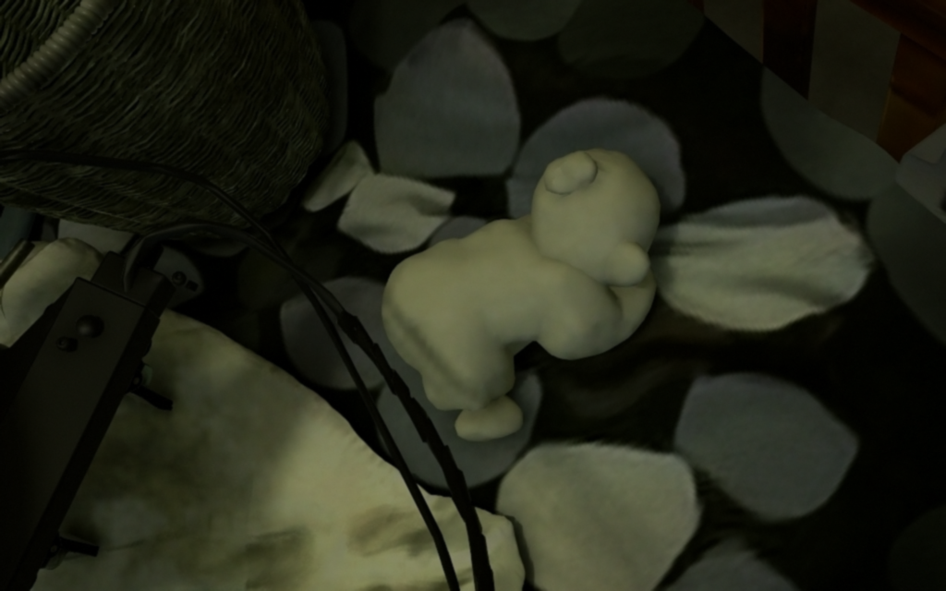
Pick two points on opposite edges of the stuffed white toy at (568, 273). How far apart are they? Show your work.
True span ≈ 15.1 cm
Opposite edges: (419, 372), (659, 213)
Apparent span = sqrt((659 - 419)^2 + (372 - 213)^2) = 288 px
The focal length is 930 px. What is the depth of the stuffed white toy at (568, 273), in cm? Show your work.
Distance from the camera = focal length * true span / apparent span = 930 * 15.1 / 288 = 48.8 cm
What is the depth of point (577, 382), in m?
0.532
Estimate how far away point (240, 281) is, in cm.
66.3
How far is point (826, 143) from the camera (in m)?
0.524
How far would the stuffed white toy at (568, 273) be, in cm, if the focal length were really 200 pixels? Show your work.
Distance from the camera = focal length * true span / apparent span = 200 * 15.1 / 288 = 10.5 cm
